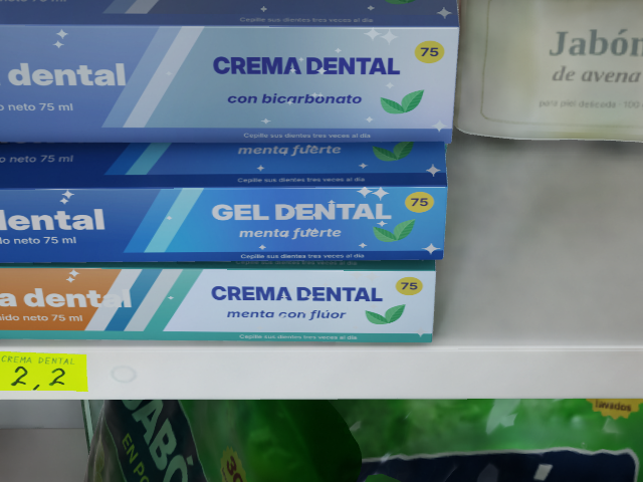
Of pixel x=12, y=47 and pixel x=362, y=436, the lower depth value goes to pixel x=12, y=47.
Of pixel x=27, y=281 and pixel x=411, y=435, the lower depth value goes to pixel x=27, y=281.
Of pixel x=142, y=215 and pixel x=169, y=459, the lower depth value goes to pixel x=142, y=215.
